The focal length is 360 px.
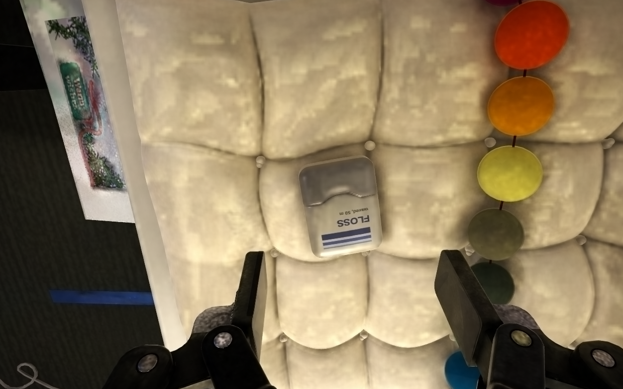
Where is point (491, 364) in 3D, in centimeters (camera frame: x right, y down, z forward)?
(4.7, 4.4, 9.3)

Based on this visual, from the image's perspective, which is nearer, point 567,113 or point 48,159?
point 567,113

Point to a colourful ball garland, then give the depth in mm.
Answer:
[509, 175], 175 mm

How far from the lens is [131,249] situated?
115.8 centimetres

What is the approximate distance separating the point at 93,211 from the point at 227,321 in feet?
1.53

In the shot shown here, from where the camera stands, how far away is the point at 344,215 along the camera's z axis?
0.631 feet

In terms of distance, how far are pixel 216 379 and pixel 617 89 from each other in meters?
0.21

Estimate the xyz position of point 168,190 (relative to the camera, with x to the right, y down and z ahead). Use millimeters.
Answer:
(-81, -2, 201)

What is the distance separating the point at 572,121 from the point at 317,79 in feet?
0.43

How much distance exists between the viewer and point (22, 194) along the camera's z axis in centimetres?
112.0

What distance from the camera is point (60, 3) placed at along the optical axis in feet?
1.29

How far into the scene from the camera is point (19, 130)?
105.3 centimetres

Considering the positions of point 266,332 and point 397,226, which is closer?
point 397,226

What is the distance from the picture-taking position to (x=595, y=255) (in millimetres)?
212

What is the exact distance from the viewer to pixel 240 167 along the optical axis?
0.21 metres

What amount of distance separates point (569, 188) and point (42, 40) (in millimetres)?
536

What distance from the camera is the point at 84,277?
3.959 feet
